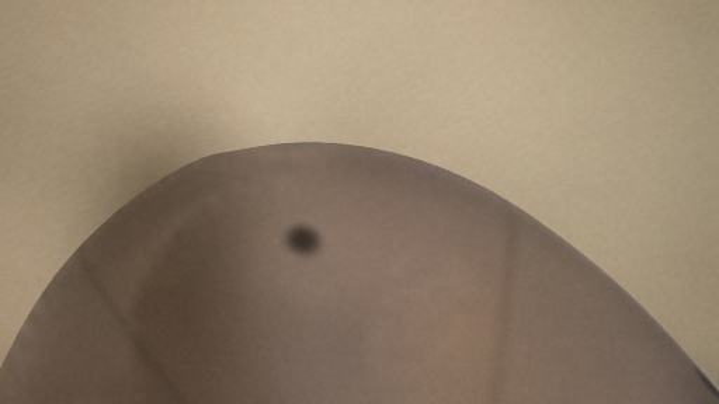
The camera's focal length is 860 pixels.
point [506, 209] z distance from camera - 134 mm
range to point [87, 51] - 254 mm
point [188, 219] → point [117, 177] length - 116 mm
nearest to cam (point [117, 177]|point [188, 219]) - point [188, 219]
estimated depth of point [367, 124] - 243 mm
